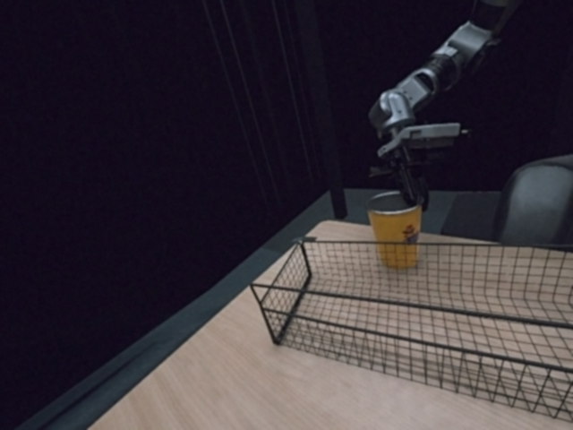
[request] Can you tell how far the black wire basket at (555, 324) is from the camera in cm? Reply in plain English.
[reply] From where the picture was taken, the black wire basket at (555, 324) is about 15.0 centimetres away.
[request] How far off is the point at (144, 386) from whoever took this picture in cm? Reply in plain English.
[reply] The point at (144, 386) is at a depth of 31.4 centimetres.
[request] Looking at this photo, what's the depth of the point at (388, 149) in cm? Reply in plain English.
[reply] The camera sees the point at (388, 149) at a depth of 37.4 centimetres.
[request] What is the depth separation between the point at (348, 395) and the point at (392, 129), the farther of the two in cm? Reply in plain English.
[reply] The depth gap between the point at (348, 395) and the farther point at (392, 129) is 13.1 centimetres.
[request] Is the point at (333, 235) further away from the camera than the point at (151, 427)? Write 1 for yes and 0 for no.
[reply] 1
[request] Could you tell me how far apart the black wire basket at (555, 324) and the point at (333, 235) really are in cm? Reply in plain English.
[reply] The Euclidean distance from the black wire basket at (555, 324) to the point at (333, 235) measures 39.4 centimetres.
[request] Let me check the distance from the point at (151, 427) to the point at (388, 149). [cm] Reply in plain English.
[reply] The point at (388, 149) lies at a distance from the point at (151, 427) of about 48.8 centimetres.
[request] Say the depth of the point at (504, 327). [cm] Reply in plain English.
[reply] Along the camera's viewing axis, the point at (504, 327) is 26.7 centimetres out.
